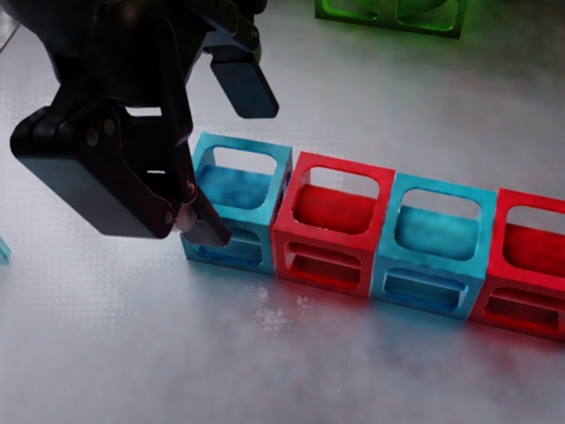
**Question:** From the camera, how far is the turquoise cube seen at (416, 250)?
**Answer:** 0.300 metres

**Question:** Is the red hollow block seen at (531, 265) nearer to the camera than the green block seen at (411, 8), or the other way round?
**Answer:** the red hollow block

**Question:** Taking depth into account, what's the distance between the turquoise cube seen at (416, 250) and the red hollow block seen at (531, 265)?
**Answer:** 0.048 metres

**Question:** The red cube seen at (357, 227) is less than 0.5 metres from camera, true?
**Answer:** yes

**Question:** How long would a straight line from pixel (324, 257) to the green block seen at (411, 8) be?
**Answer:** 0.182 metres

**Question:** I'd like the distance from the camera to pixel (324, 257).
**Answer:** 0.316 metres

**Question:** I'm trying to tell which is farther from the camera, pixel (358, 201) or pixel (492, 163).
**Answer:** pixel (492, 163)

